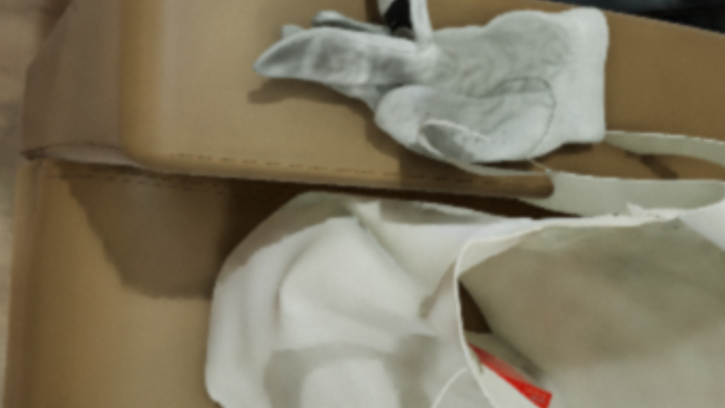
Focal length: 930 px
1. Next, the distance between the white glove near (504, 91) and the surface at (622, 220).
Approximately 0.088 metres.
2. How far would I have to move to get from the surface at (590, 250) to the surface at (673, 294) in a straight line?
It comes to 0.056 metres.
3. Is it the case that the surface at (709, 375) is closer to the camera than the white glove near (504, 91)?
No.
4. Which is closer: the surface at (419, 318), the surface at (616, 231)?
It's the surface at (419, 318).
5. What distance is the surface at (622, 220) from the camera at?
The surface at (622, 220) sits about 0.395 metres away.
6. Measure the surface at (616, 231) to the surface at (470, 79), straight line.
Around 0.169 metres.
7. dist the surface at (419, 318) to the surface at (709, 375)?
Looks like 0.283 metres.
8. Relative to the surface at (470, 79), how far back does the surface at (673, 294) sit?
Just about 0.154 metres.
